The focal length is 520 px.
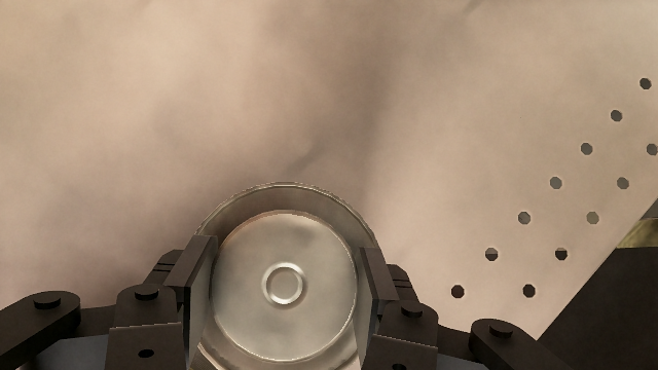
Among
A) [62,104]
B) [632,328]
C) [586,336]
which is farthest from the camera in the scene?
[586,336]

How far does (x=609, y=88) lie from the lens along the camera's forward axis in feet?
0.914

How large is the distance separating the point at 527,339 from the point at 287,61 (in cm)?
19.4

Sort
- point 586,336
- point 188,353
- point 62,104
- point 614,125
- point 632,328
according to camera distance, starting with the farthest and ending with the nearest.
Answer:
point 586,336 → point 632,328 → point 614,125 → point 62,104 → point 188,353

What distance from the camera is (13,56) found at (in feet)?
0.837

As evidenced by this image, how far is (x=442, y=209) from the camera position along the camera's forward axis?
10.29 inches

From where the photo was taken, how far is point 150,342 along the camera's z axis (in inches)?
3.44

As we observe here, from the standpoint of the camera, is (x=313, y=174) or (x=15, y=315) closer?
(x=15, y=315)

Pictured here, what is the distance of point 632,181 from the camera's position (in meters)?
0.272

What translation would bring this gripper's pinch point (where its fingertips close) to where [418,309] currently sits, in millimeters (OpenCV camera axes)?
(33, 0, -41)

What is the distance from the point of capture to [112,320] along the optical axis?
0.365ft

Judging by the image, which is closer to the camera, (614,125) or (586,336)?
(614,125)

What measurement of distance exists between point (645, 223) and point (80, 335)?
5.502ft

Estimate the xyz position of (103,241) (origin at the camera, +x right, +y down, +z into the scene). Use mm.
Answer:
(-106, 26, 246)

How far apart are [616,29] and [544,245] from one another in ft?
0.416

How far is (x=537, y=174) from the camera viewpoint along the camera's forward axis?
26.8 cm

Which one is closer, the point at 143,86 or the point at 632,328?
the point at 143,86

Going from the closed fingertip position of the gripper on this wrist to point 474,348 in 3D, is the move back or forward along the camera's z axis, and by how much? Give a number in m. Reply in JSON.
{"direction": "back", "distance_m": 0.045}

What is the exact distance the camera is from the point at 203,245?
146 mm

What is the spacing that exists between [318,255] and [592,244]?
0.179 meters

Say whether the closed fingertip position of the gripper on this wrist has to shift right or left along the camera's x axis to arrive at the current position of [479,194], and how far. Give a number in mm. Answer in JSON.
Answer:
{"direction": "right", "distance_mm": 89}

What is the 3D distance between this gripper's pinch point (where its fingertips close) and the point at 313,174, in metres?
0.108

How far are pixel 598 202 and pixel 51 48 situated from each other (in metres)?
0.286

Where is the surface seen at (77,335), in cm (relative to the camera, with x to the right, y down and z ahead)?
(-5.0, 3.0, 10.5)

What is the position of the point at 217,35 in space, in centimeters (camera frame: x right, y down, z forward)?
(-5.7, -7.6, 26.5)

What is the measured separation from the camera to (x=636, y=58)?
28.3cm

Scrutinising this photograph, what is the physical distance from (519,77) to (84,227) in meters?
0.231
